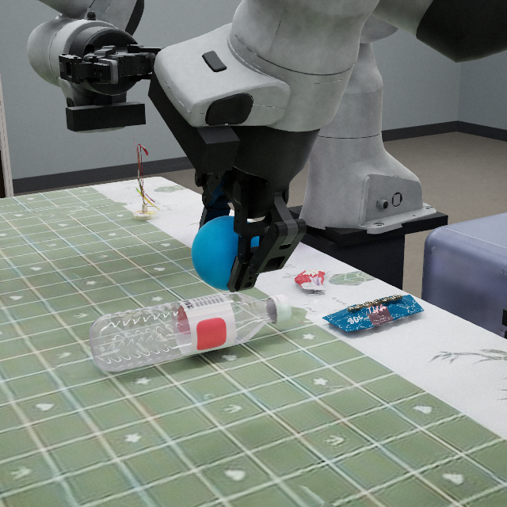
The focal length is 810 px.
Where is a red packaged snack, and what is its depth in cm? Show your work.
Position in the image: (317, 276)
Opposite edges: (294, 278), (323, 280)
Apparent span = sqrt((323 - 294)**2 + (280 - 278)**2) = 29 px
Physical span ~ 3.8 cm
Depth = focal length * physical span / apparent span = 810 * 3.8 / 29 = 106.1 cm
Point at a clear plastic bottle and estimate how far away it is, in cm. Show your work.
Position in the image: (146, 337)
Opposite edges: (90, 347), (276, 310)
Apparent span = sqrt((276 - 90)**2 + (347 - 310)**2) = 190 px
Physical span ~ 20.5 cm
Depth = focal length * physical span / apparent span = 810 * 20.5 / 190 = 87.4 cm
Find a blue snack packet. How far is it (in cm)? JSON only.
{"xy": [394, 310], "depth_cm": 93.1}
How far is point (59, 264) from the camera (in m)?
1.142
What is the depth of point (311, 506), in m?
0.610
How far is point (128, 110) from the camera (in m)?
0.962
